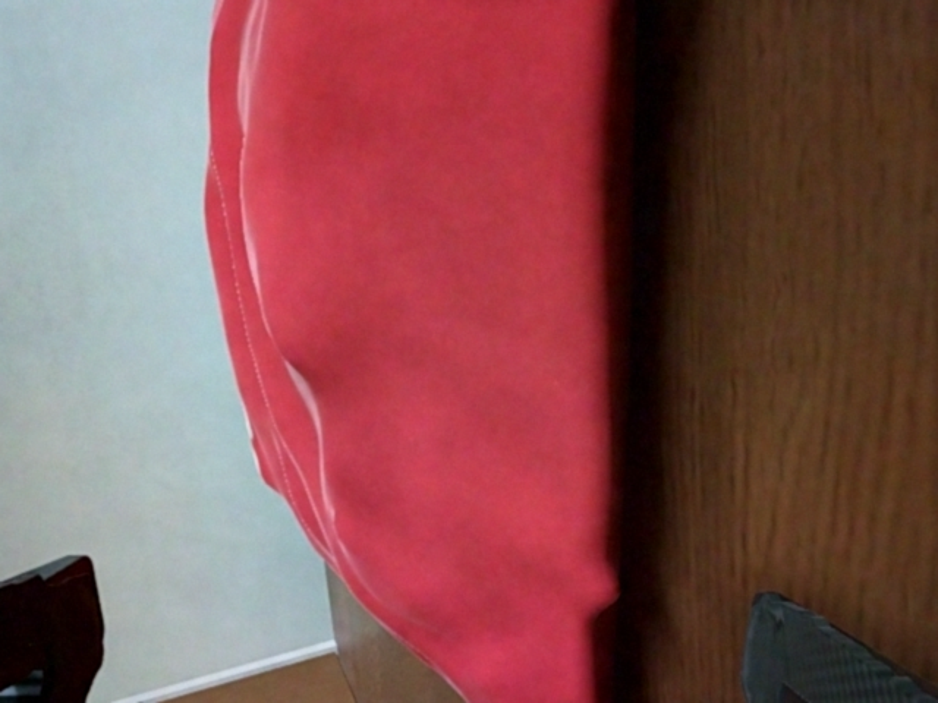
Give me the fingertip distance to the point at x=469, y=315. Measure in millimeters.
40 millimeters in a straight line.
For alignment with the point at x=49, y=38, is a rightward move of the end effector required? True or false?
false
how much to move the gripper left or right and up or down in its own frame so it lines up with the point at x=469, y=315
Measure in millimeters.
Move 6 millimeters to the right and 36 millimeters up.
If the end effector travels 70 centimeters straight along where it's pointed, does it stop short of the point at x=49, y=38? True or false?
false
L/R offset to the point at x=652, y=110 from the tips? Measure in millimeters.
Looks like 34 millimeters to the right.
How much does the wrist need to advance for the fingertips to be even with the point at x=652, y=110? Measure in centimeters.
It's 3.5 centimeters.
